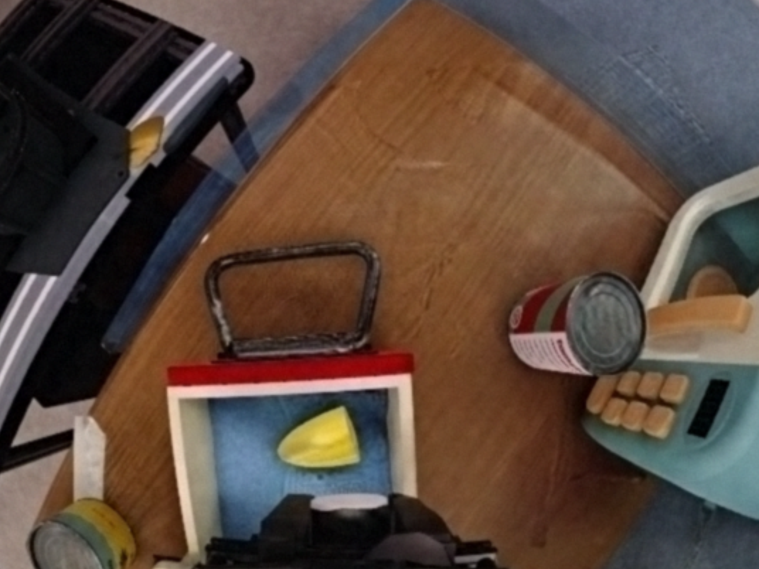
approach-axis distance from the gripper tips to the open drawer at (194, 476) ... 18 millimetres
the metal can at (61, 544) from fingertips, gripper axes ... Left by 190 millimetres, then down by 61 millimetres, then forward by 41 millimetres
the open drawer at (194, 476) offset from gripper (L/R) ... Left by 76 millimetres
